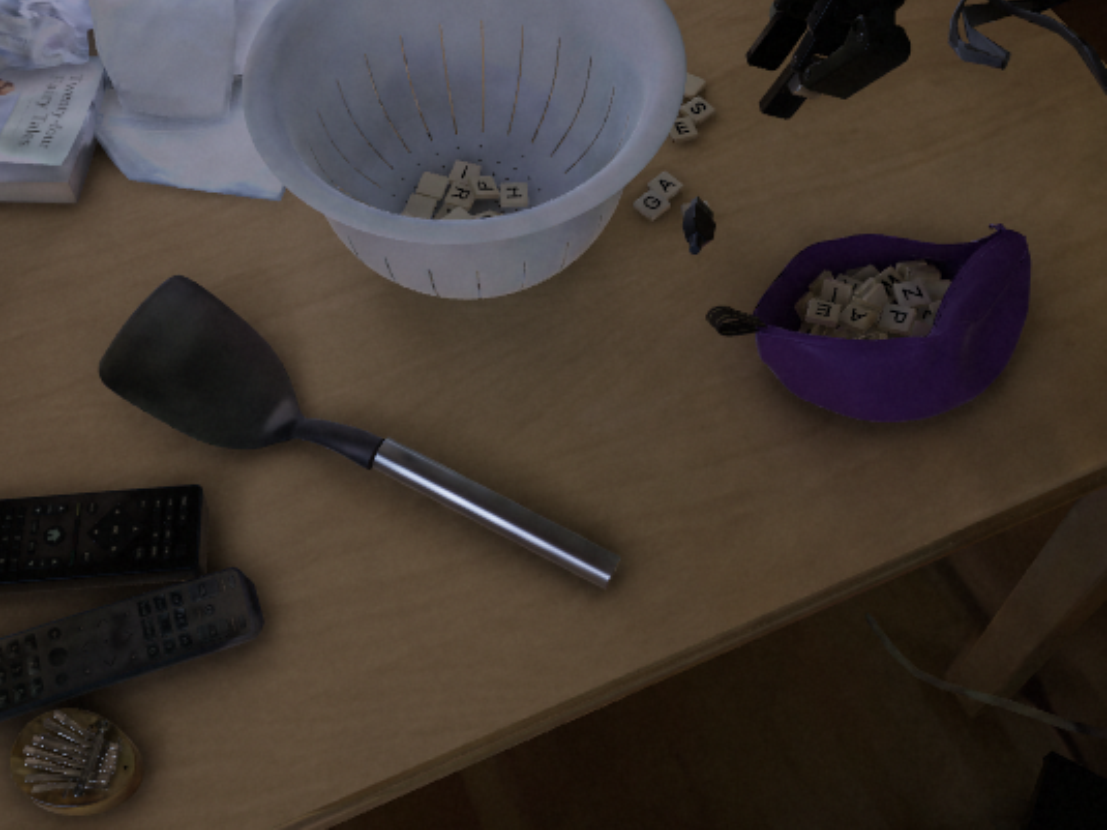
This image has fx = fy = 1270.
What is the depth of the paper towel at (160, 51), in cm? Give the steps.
Real span ≈ 10.3 cm
Edges: (101, 60), (235, 40)
Span in pixels = √((235 - 101)² + (60 - 40)²) = 135 px
Distance from the camera = focal length × real span / span in pixels = 1270 × 10.3 / 135 = 96.9 cm
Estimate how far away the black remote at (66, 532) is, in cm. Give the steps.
Real span ≈ 5.8 cm
Edges: (64, 494), (71, 589)
Span in pixels = √((71 - 64)² + (589 - 494)²) = 95 px
Distance from the camera = focal length × real span / span in pixels = 1270 × 5.8 / 95 = 77.5 cm
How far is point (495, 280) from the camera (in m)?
0.774
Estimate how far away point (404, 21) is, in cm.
86.5
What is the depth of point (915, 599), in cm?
149.3
